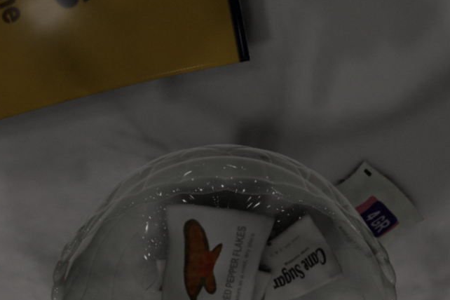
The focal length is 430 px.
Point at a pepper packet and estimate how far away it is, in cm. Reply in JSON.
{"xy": [203, 289], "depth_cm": 18.5}
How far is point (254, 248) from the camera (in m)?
0.18
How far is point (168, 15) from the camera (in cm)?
12.2
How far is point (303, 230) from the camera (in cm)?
17.9
